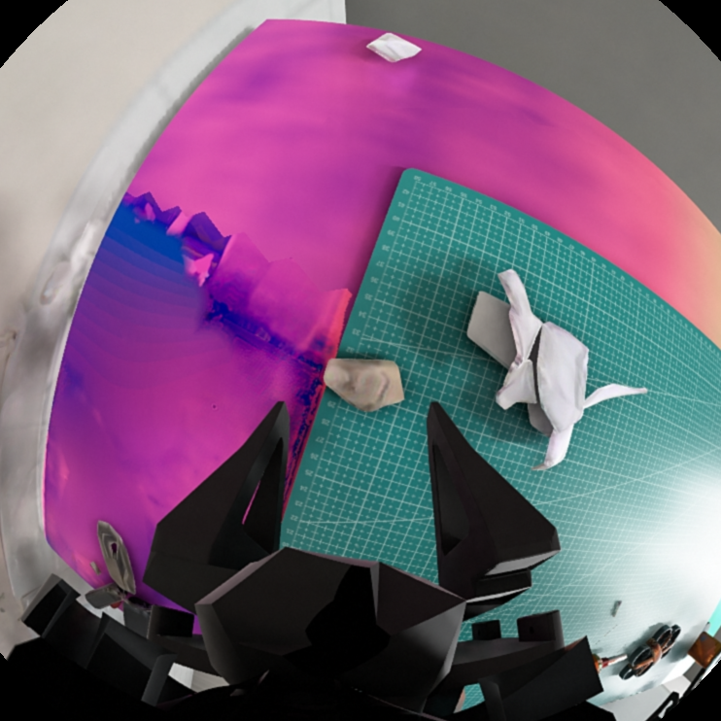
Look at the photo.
> Determine whether the black car keys near (118, 572) or the crumpled white tissue near (521, 339) is closer to the camera.
The crumpled white tissue
> Please compute the straight-line distance between the surface at (199, 314) and the crumpled white tissue near (521, 339). Give it in centimeters.
17.5 cm
> Check if the surface at (226, 629) is closer to camera than the beige scrap near (360, 376).
Yes
> I'd like the distance from the camera to the folded white paper near (393, 50). Give it in centimeters.
16.5 cm
> Checking: how far is the surface at (414, 500) from my camera right now (centimeters)?
16.5 cm
> I need the actual distance from the beige scrap near (360, 376) to the surface at (107, 558), not the on-screen one. Give it in centimeters.
25.2 cm
> How far does the surface at (107, 558) lie from the point of view of this shot (centimeters)?
16.5 cm
> The surface at (309, 450) — depth (centimeters)?
16.5 cm
